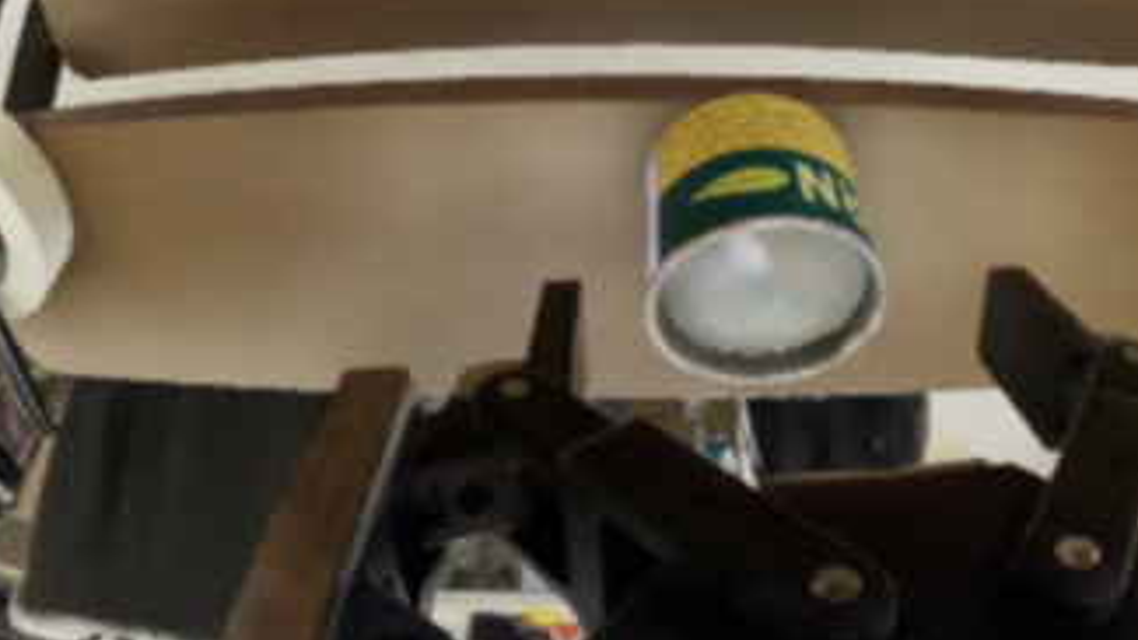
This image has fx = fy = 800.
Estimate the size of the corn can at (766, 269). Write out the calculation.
Actual size ≈ 8.3 cm
Edge pixels: (766, 94), (766, 380)
Apparent size = 380 − 94 = 286 px
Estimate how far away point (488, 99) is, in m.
0.232
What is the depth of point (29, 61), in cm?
33.9
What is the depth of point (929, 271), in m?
0.280
